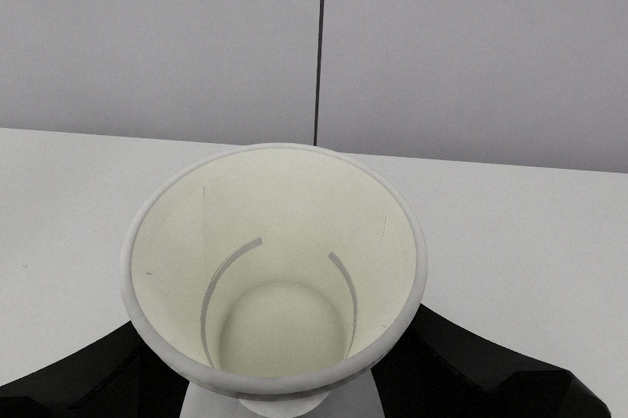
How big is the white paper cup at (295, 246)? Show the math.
Physical size ≈ 7.1 cm
Endpoints: (173, 369), (373, 169)
Size in pixels = √((373 - 173)² + (369 - 169)²) = 283 px
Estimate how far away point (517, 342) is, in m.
0.163
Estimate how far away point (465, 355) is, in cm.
5.8
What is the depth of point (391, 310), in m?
0.068
